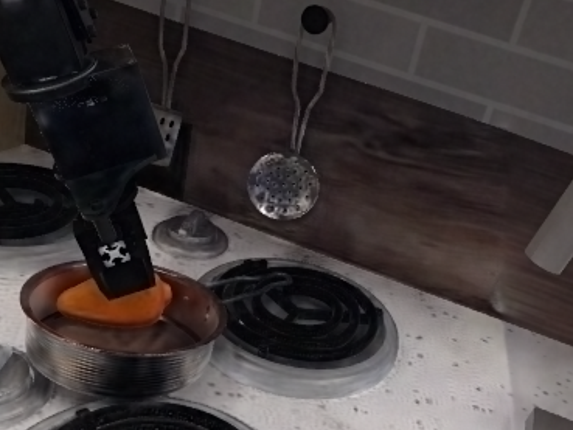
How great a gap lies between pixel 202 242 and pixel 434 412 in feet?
0.66

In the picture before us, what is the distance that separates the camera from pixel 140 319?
1.188 feet

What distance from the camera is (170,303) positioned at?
1.284 feet

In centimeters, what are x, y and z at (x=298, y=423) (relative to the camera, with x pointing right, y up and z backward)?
(0.7, -10.8, -34.5)

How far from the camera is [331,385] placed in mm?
363

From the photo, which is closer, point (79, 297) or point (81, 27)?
point (81, 27)

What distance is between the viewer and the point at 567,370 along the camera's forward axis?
1.433ft

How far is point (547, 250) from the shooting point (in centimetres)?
28.0

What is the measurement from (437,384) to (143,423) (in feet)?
0.59

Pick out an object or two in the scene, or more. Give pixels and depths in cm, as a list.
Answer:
- slotted spatula (177, 115): 50.8 cm
- stove knob (5, 373): 32.5 cm
- silver slotted ladle (308, 177): 48.8 cm

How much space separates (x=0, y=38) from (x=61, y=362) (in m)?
0.14

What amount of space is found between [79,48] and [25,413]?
0.538 ft

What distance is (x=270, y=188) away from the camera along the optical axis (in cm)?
49.4

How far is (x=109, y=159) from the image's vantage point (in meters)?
0.31

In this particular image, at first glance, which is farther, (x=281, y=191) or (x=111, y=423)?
(x=281, y=191)

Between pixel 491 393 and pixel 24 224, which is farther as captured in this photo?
pixel 24 224

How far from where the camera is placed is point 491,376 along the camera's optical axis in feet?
1.36

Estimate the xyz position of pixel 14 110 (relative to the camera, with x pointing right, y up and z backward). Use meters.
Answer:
(-0.211, 0.081, -0.560)
